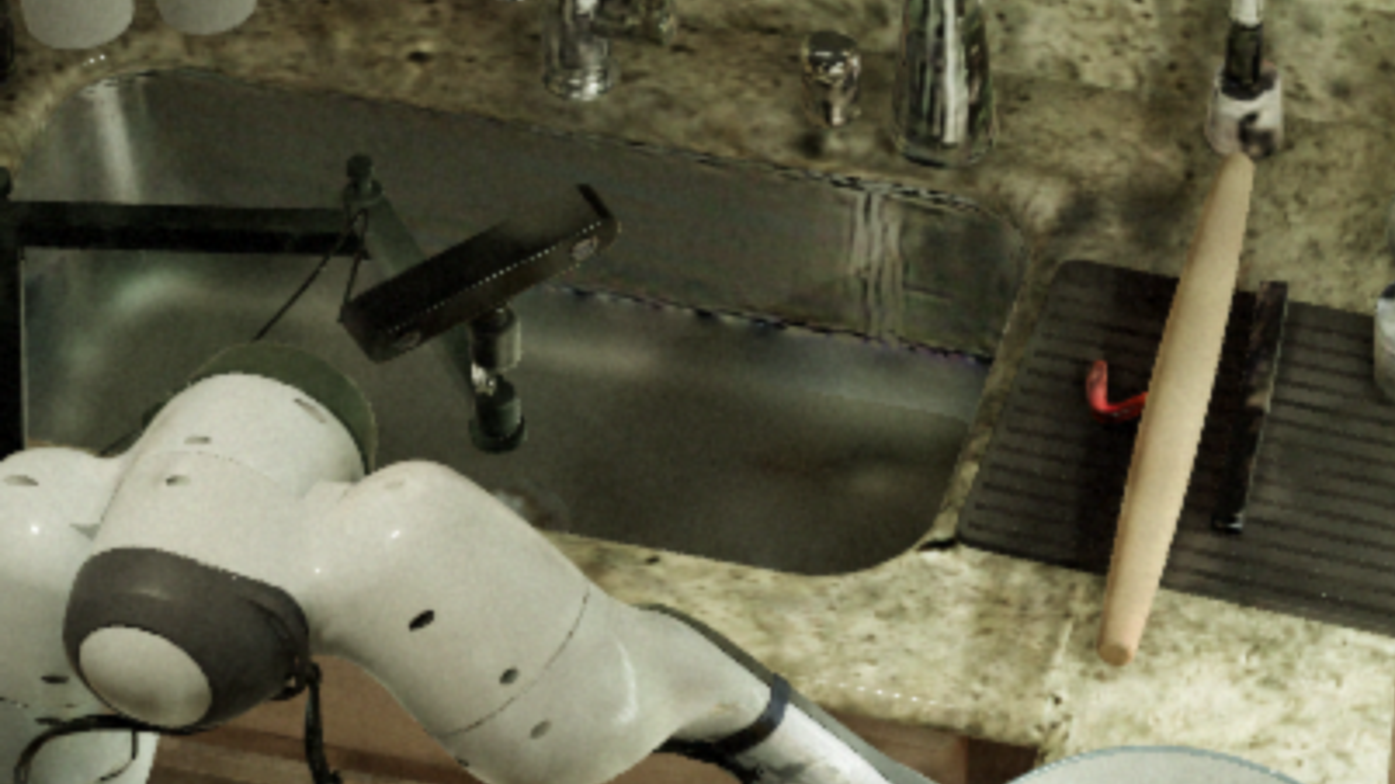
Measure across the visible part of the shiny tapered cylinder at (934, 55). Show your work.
True size ≈ 6.3 cm
Endpoints: (899, 55), (988, 55)
Apparent size = 988 − 899 = 89 px
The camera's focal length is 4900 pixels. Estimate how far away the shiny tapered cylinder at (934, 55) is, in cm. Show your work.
Depth = focal length × true size / apparent size = 4900 × 6.3 / 89 = 346.9 cm
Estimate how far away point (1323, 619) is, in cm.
318.7
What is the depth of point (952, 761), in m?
3.23
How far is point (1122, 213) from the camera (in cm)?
346.2
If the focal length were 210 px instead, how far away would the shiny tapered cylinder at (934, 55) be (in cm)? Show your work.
Depth = focal length × true size / apparent size = 210 × 6.3 / 89 = 14.9 cm
